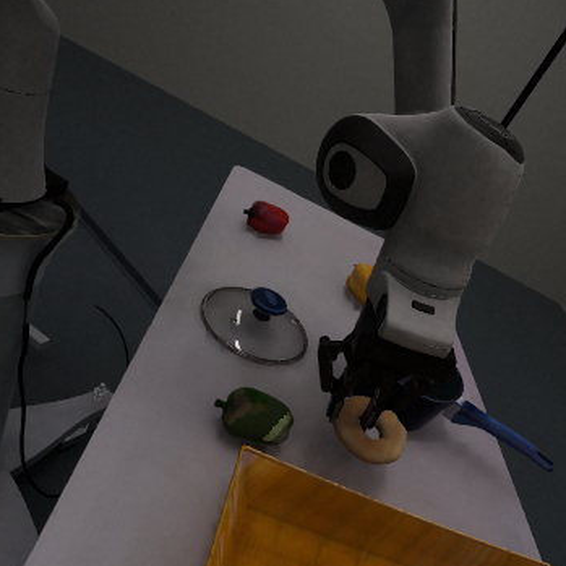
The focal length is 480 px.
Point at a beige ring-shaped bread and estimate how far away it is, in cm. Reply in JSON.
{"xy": [386, 445], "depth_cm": 55.8}
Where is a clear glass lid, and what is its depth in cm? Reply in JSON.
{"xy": [234, 320], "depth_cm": 68.7}
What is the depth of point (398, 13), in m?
0.462
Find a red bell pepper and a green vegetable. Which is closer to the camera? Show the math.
Red bell pepper: pixel (268, 224), depth ~ 94.1 cm
Green vegetable: pixel (252, 415), depth ~ 52.4 cm
Compare the depths: 52.4 < 94.1
Closer: green vegetable
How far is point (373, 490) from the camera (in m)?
0.601
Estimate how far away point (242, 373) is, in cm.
63.9
